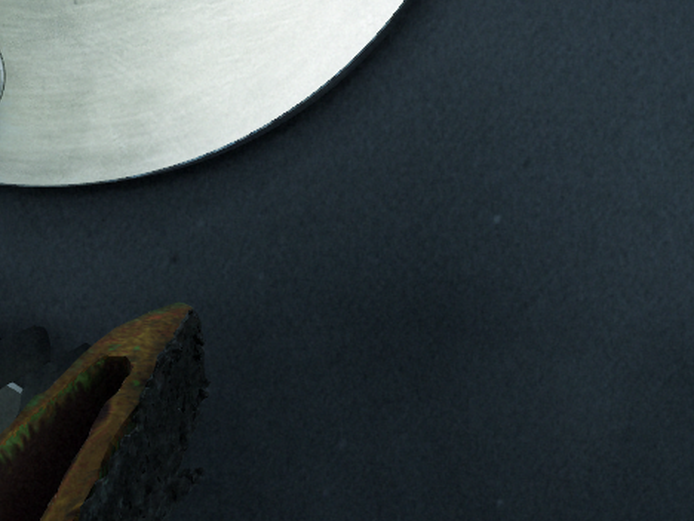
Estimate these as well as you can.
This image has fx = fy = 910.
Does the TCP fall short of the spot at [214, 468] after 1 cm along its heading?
Yes.
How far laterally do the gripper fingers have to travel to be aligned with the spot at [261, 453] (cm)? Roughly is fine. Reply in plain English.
Roughly 4 cm left for the spot at [261, 453].
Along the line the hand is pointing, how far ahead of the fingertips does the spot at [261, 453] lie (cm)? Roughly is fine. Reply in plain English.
3 cm more.
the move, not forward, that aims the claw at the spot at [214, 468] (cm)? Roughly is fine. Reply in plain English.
Translate 4 cm left and 4 cm down.
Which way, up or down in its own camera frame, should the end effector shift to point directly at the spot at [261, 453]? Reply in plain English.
I'd say down.
